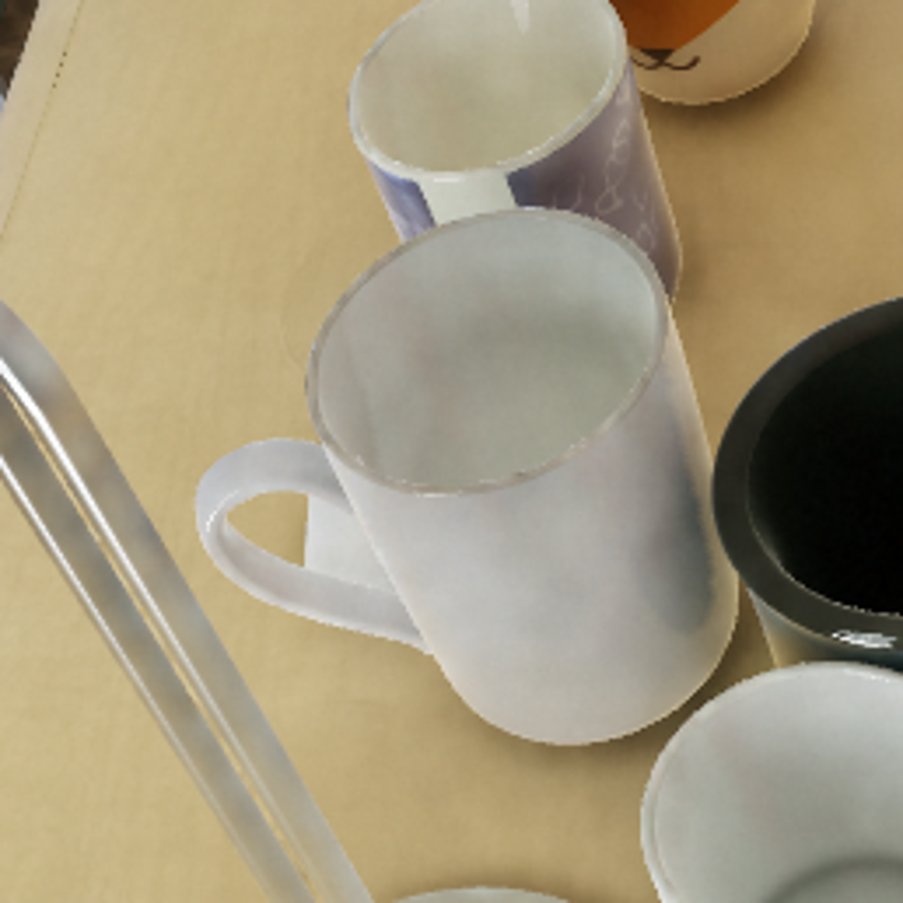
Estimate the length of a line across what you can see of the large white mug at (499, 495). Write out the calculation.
True span ≈ 11.8 cm
Edge pixels: (419, 647), (634, 245)
Span in the image = √((634 − 419)² + (647 − 245)²) = 456 px
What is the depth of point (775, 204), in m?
0.79
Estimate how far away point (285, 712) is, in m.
0.75
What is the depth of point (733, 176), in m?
0.80
